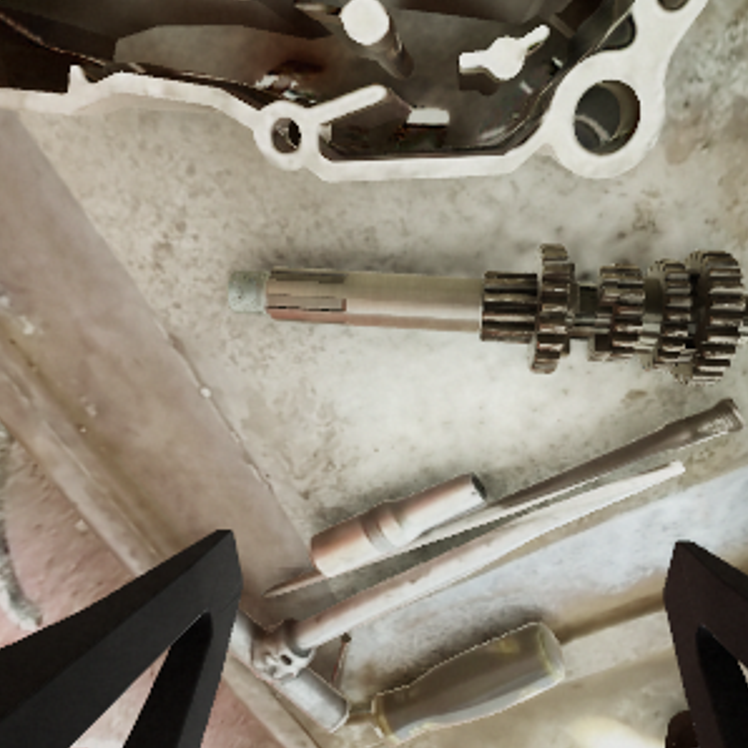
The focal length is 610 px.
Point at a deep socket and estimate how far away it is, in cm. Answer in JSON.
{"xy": [365, 530], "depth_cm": 27.9}
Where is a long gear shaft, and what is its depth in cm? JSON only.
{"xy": [648, 322], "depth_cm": 21.6}
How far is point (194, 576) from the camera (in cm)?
9.5
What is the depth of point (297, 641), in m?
0.314
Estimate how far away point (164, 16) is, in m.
0.185
